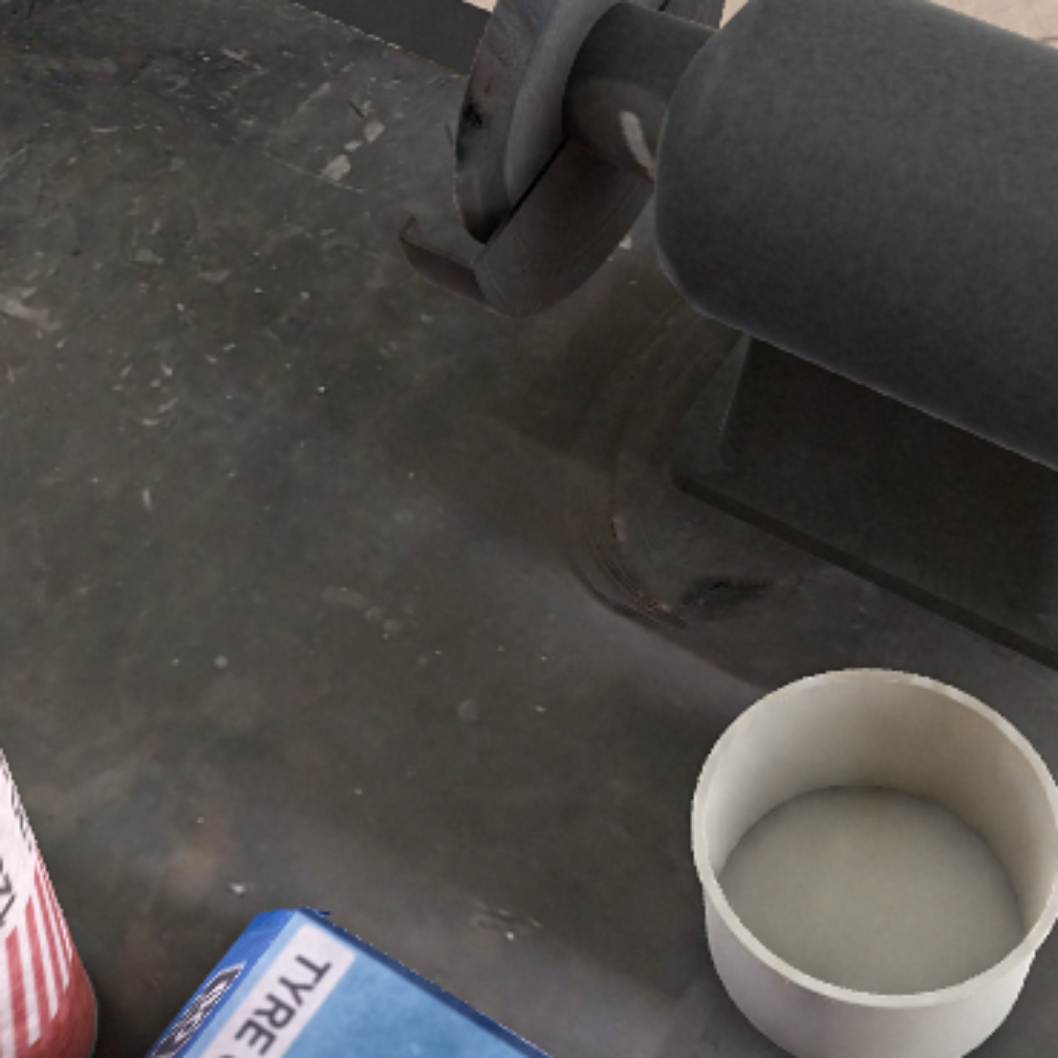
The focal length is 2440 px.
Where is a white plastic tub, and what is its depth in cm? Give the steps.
Pixel: (910, 798)
Opposite edges: (777, 1046), (956, 688)
Apparent size = √((956 − 777)² + (1046 − 688)²) = 400 px
Actual size ≈ 11.3 cm
Distance from the camera = focal length × actual size / apparent size = 2440 × 11.3 / 400 = 68.9 cm
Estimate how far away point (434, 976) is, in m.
0.718
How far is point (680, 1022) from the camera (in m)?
0.704
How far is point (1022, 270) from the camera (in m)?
0.649
